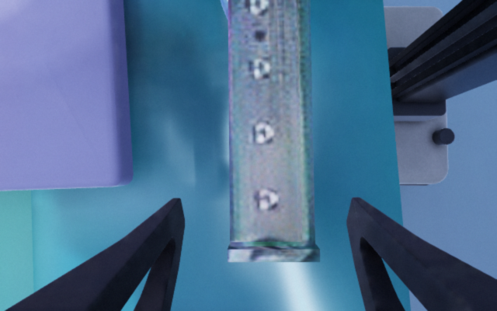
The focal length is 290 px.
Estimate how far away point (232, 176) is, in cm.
12.8
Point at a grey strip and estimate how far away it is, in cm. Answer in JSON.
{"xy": [256, 124], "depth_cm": 12.9}
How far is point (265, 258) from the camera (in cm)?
12.4
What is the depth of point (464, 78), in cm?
49.0
